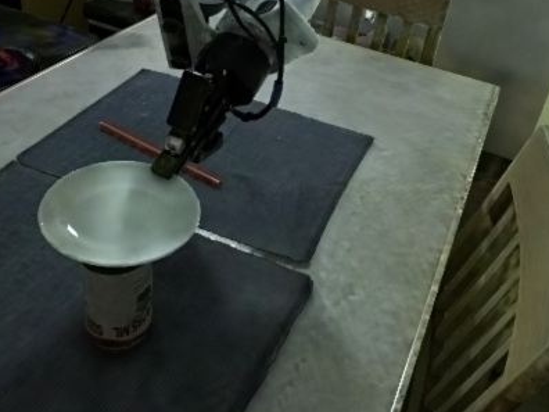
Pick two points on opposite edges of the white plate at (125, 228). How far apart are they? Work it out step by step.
Actual size ≈ 13.9 cm
Edges: (37, 214), (200, 214)
Size in the image = 200 - 37 = 163 px
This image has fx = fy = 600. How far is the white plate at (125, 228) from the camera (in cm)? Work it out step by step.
Depth = focal length · actual size / size in the image = 600 · 13.9 / 163 = 51.2 cm
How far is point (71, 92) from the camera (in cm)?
100.1
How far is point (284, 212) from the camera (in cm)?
81.4
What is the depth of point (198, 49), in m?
0.708
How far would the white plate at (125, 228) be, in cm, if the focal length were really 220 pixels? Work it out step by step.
Depth = focal length · actual size / size in the image = 220 · 13.9 / 163 = 18.8 cm
